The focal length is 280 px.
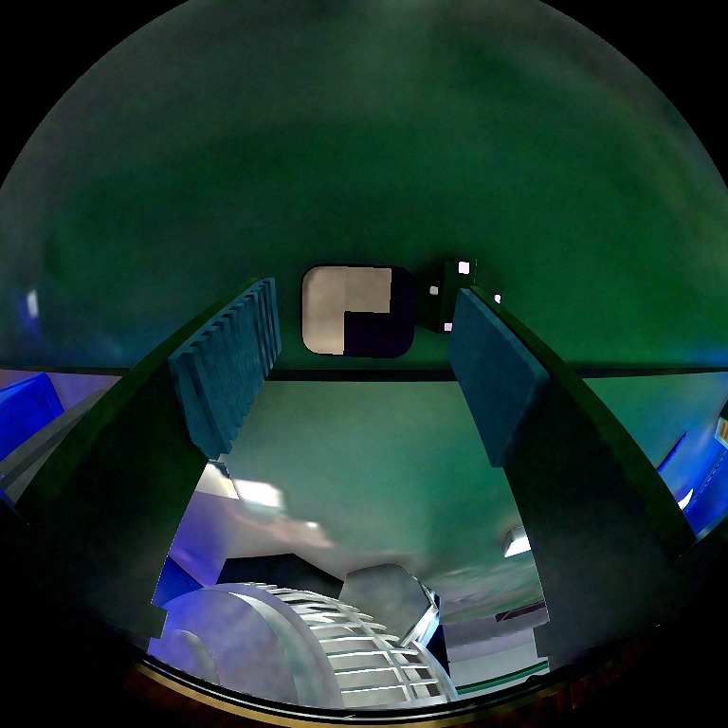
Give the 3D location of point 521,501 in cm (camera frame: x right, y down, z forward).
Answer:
(2.8, 2.5, 4.0)

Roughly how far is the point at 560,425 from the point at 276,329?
0.248 feet

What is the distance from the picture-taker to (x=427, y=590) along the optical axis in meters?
0.14

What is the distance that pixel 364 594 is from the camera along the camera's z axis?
5.47 inches

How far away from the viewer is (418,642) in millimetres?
107

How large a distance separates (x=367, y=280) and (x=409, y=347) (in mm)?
31

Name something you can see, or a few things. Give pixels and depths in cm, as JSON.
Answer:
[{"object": "beige l-shaped panel", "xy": [366, 293], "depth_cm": 10.1}]

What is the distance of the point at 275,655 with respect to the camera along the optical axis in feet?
0.21

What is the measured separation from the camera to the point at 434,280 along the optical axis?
3.82 inches

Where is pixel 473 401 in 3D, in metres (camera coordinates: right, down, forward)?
(0.026, 0.009, 0.062)

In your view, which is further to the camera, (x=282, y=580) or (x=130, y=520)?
(x=282, y=580)

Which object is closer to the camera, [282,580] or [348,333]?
[348,333]

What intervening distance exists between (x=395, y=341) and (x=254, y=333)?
5.8 centimetres

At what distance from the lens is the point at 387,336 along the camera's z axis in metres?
0.11

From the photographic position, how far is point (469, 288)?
74 mm

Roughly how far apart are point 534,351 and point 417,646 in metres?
0.18

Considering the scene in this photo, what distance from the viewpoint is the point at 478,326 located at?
0.06 m

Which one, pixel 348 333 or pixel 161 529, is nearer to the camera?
pixel 161 529
